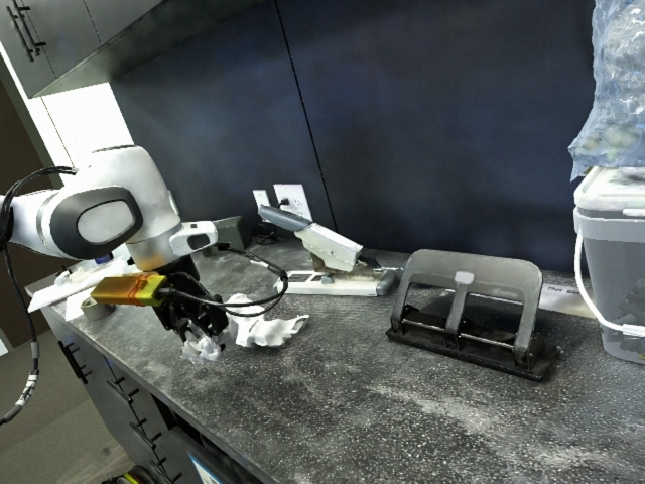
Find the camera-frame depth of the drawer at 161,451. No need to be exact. approx. 123cm
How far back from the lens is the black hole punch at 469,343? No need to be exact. approx. 69cm
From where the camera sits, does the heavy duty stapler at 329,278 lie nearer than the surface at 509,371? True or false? false
